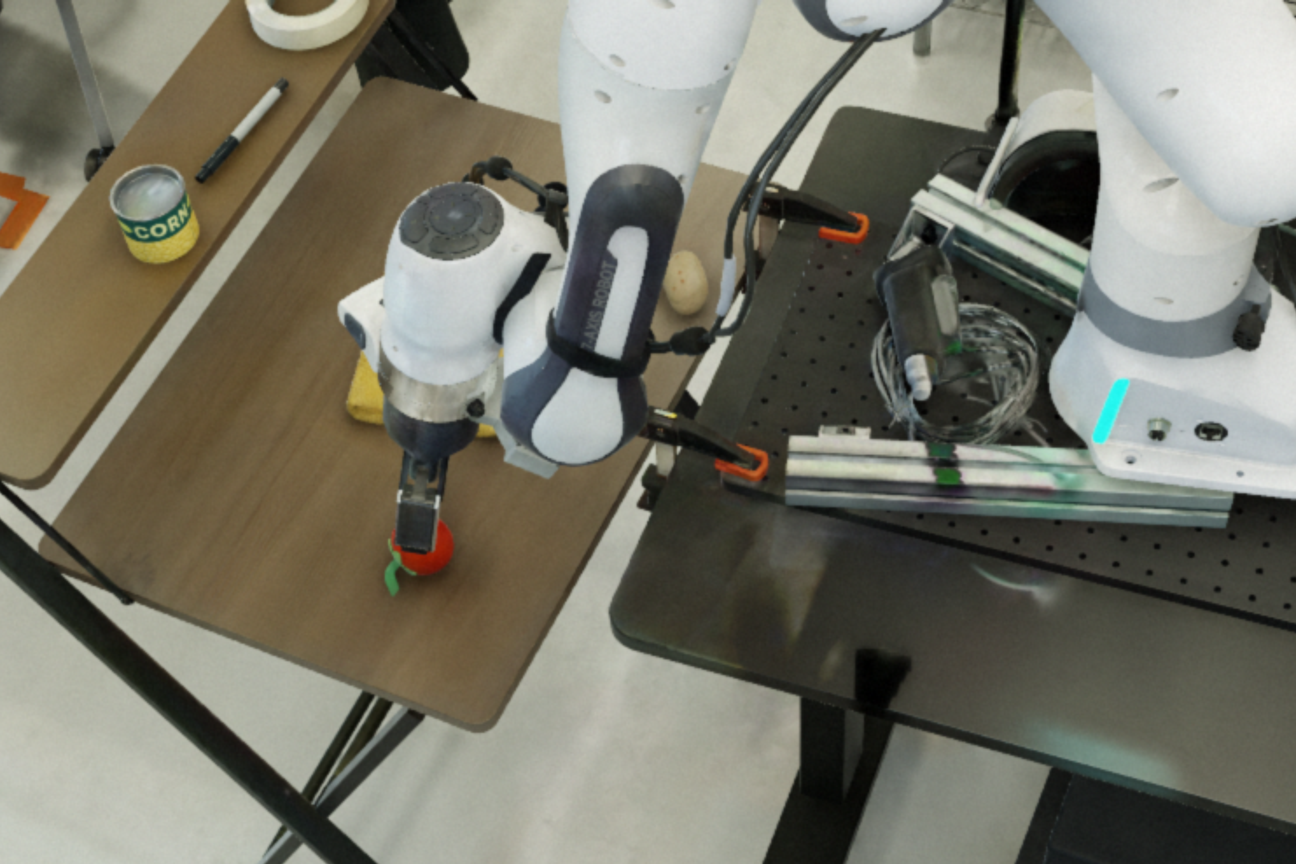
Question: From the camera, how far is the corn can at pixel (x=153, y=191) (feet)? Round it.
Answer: Roughly 6 ft.

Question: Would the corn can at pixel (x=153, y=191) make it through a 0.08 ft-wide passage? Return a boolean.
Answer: False

